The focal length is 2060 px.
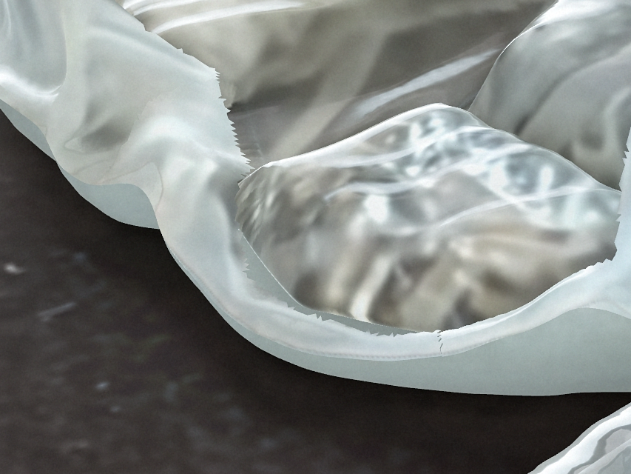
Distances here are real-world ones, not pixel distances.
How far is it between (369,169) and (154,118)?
0.05 m

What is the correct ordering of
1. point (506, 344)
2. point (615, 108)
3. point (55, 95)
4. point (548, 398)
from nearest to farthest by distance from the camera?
point (506, 344)
point (548, 398)
point (615, 108)
point (55, 95)

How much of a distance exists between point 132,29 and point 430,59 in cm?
7.2

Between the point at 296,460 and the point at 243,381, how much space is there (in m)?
0.03

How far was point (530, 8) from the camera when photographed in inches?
19.21

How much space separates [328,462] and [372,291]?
36mm

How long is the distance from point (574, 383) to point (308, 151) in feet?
0.31

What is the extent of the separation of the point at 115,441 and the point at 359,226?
0.06 m

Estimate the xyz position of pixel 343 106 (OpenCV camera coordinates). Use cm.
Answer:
(0.6, -2.9, 45.9)

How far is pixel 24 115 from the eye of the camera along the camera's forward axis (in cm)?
45.2

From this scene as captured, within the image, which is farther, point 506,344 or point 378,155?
point 378,155

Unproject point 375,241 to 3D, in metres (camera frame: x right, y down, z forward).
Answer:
(0.012, 0.001, 0.398)

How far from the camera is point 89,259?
0.44 m

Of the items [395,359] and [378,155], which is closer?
[395,359]

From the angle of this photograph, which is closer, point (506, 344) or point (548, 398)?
point (506, 344)

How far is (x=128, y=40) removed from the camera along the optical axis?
442 millimetres

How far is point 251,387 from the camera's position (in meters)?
0.40

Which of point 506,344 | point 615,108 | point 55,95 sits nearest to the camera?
point 506,344

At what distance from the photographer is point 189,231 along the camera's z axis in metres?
0.42

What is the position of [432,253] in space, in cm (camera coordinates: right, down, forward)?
(2.2, 0.3, 39.4)

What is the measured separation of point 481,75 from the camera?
0.47 metres

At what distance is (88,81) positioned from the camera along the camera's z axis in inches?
17.39

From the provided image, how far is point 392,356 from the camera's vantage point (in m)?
0.38
